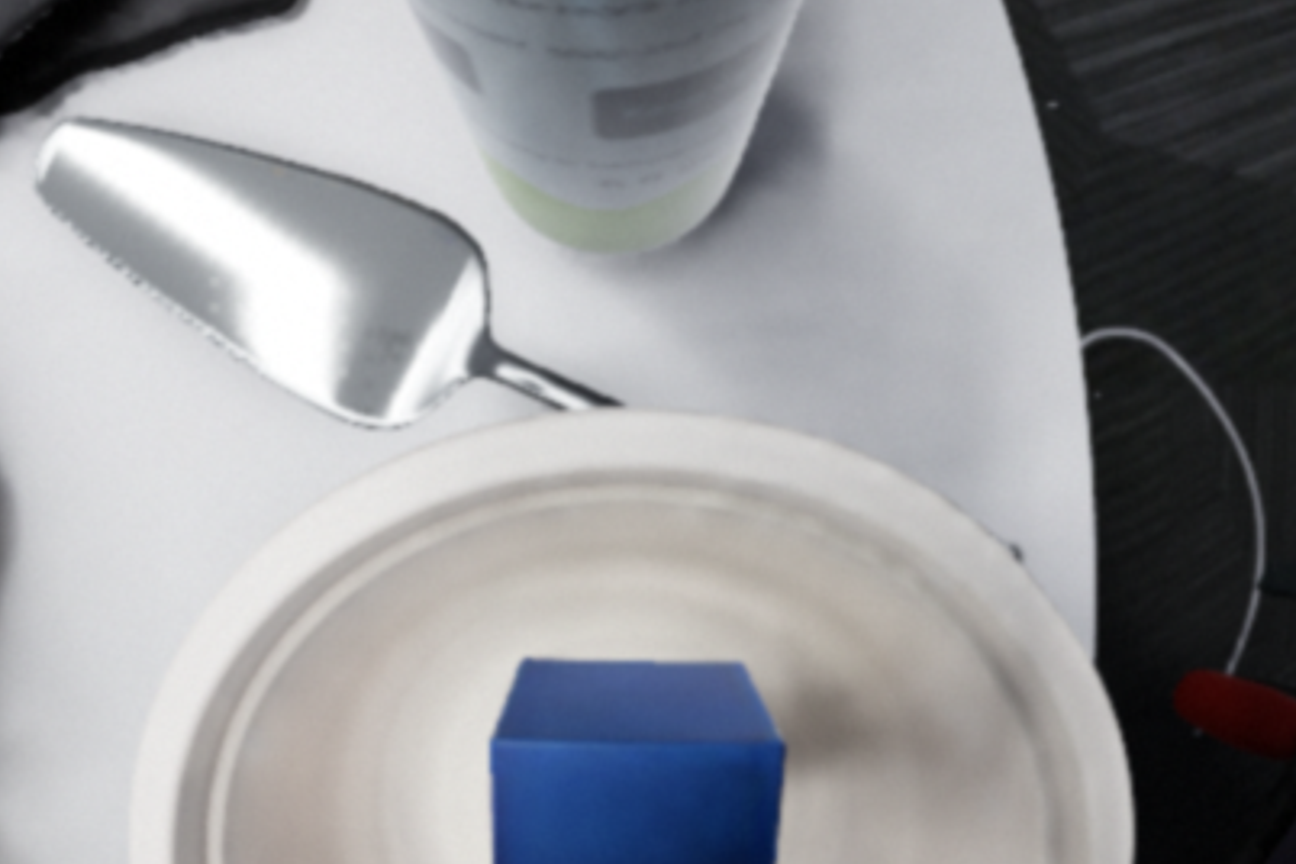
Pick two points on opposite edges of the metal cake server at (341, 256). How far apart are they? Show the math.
True span ≈ 4.5 cm
Opposite edges: (277, 386), (377, 187)
Span in the image = √((377 - 277)² + (386 - 187)²) = 223 px
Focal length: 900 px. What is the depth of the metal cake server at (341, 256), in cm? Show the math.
Distance = focal length · true span / span in the image = 900 · 4.5 / 223 = 18.2 cm
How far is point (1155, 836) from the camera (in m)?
0.875
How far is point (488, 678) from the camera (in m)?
0.169
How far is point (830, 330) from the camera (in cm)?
17.6
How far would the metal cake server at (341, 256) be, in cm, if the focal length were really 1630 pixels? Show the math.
Distance = focal length · true span / span in the image = 1630 · 4.5 / 223 = 32.9 cm
